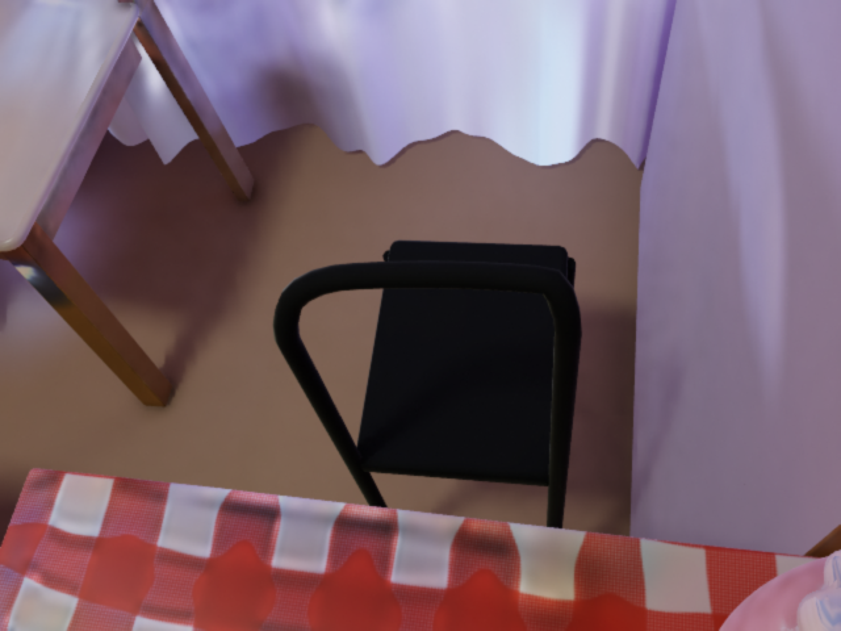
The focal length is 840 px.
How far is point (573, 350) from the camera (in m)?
0.543
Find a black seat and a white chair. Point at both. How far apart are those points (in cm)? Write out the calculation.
Black seat: pixel (459, 360), depth ≈ 85.6 cm
White chair: pixel (44, 142), depth ≈ 91.9 cm
Offset across the image ≈ 50.6 cm
Depth offset = 91.9 − 85.6 = 6.3 cm
Total distance = √(offset across the image² + depth offset²) = √(50.6² + 6.3²) = 51.0 cm
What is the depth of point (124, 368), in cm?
114.4
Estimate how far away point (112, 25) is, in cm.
100.0
